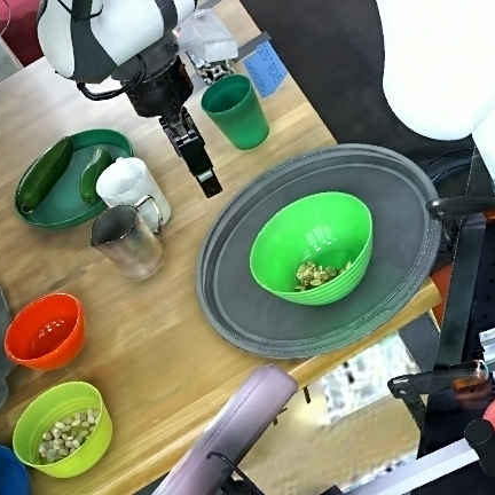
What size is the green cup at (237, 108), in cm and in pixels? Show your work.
Real size ~ 10.3 cm
Opposite edges: (215, 82), (264, 139)
Size in the image = sqrt((264 - 215)**2 + (139 - 82)**2) = 75 px
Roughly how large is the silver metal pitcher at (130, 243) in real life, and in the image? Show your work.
Real size ~ 10.2 cm
Opposite edges: (116, 205), (143, 279)
Size in the image = sqrt((143 - 116)**2 + (279 - 205)**2) = 79 px
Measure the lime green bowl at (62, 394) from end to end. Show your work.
Real size ~ 11.8 cm
Opposite edges: (16, 455), (106, 410)
Size in the image = sqrt((106 - 16)**2 + (455 - 410)**2) = 101 px
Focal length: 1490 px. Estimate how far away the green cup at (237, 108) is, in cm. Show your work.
Depth = focal length * real size / size in the image = 1490 * 10.3 / 75 = 204.6 cm
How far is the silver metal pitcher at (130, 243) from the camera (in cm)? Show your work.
Depth = focal length * real size / size in the image = 1490 * 10.2 / 79 = 192.4 cm
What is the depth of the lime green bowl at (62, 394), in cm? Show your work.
Depth = focal length * real size / size in the image = 1490 * 11.8 / 101 = 174.1 cm
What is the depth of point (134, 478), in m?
1.735
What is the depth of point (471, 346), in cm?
164.5
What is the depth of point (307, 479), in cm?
228.1
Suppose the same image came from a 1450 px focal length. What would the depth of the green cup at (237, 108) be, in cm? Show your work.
Depth = focal length * real size / size in the image = 1450 * 10.3 / 75 = 199.1 cm
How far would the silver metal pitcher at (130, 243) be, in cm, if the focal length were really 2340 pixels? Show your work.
Depth = focal length * real size / size in the image = 2340 * 10.2 / 79 = 302.1 cm
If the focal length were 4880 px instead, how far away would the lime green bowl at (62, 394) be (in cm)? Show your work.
Depth = focal length * real size / size in the image = 4880 * 11.8 / 101 = 570.1 cm
